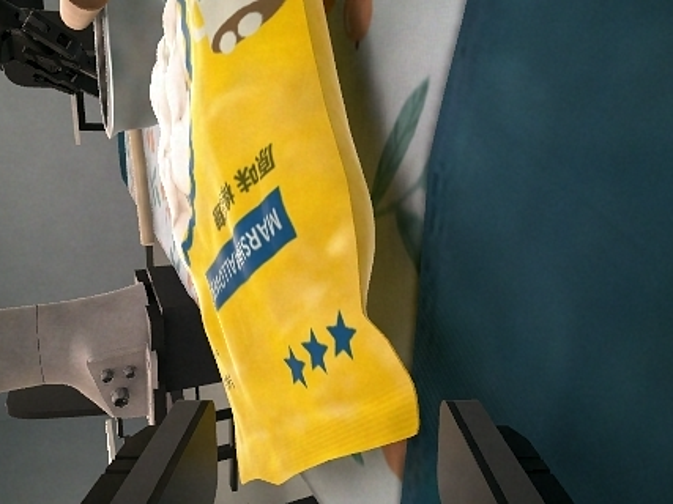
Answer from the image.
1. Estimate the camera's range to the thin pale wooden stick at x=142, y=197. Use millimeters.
674 mm
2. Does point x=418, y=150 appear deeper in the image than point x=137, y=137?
No
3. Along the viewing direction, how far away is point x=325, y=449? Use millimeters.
159 mm
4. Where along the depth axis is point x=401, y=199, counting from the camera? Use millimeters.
164 mm
